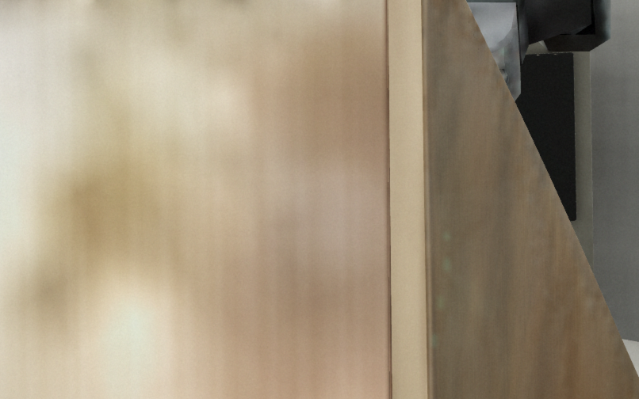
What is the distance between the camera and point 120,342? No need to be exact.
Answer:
~19 inches
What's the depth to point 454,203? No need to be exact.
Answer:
~19 inches
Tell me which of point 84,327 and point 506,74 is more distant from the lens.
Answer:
point 506,74
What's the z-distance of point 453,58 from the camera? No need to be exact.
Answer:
~19 inches
